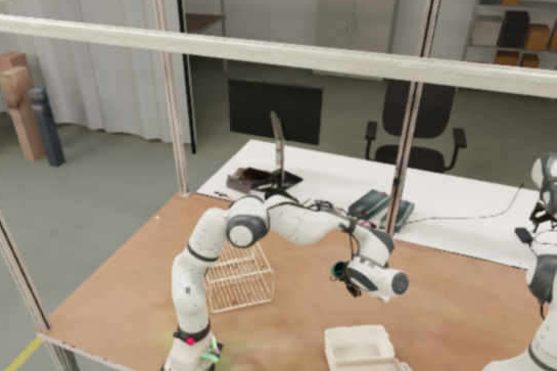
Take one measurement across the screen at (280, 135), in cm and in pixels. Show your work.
Physical span ≈ 52.0 cm
Opposite edges: (230, 130), (319, 140)
Apparent span = √((319 − 230)² + (140 − 130)²) = 90 px
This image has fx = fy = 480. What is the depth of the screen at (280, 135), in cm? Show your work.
Distance from the camera = focal length × physical span ÷ apparent span = 480 × 52.0 ÷ 90 = 277.3 cm
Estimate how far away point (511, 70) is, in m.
0.712
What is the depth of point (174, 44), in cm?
94.3
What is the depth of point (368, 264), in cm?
144.2
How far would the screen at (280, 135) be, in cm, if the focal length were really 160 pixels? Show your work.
Distance from the camera = focal length × physical span ÷ apparent span = 160 × 52.0 ÷ 90 = 92.4 cm
